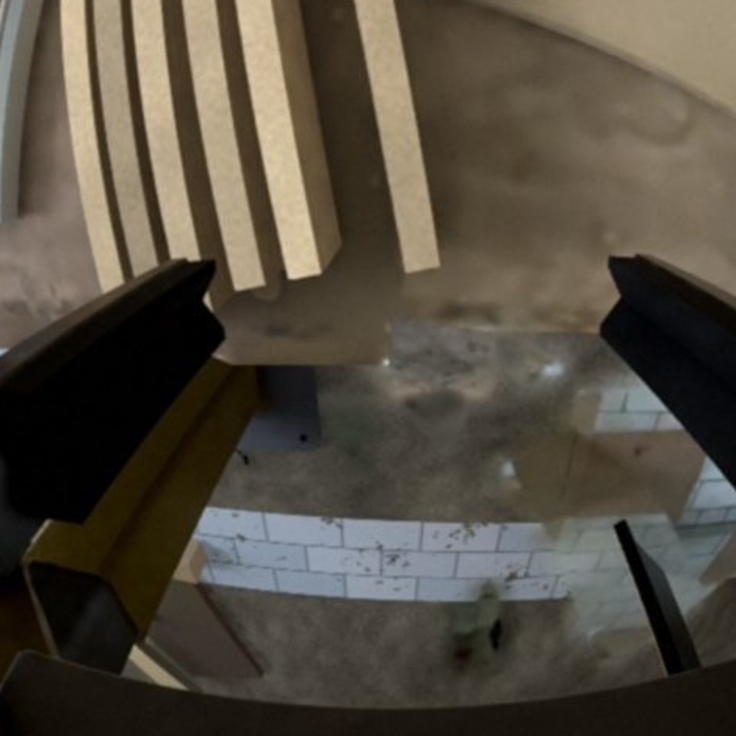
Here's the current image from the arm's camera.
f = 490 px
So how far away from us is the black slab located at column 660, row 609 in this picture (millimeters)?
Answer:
1018 mm
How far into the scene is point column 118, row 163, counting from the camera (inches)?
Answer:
6.7 in
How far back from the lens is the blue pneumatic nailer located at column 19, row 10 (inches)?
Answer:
6.6 in
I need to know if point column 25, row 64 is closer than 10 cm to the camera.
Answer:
No
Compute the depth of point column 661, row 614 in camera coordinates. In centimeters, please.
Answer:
100.4 cm
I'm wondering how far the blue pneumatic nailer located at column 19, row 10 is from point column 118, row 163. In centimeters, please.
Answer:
13.9 cm
